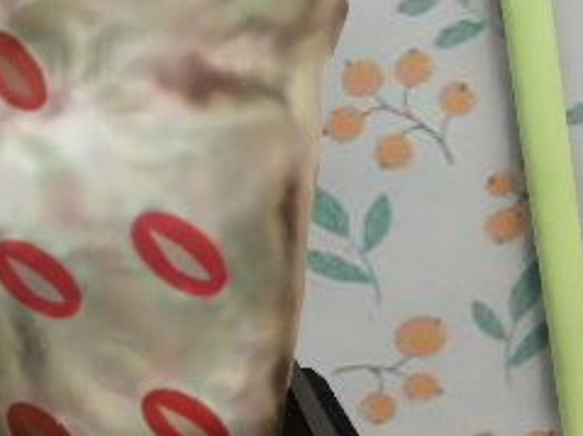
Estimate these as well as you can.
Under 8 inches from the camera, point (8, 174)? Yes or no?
Yes

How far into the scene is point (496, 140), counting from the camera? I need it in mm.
Approx. 323 millimetres

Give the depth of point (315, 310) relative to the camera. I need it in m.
Approx. 0.325 metres

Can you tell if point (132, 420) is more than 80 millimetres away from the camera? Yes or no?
Yes

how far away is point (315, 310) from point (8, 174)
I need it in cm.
Approx. 25.4 centimetres

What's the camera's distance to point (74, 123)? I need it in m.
Approx. 0.088 metres

